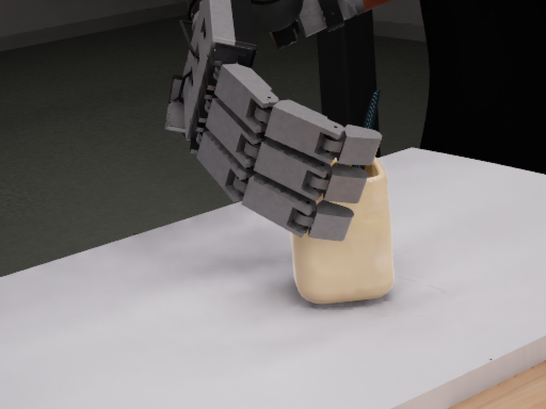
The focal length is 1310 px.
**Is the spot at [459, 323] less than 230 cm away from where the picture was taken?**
yes

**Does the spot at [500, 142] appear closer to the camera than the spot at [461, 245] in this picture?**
no

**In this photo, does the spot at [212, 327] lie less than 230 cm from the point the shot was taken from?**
yes

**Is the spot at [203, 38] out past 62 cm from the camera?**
yes

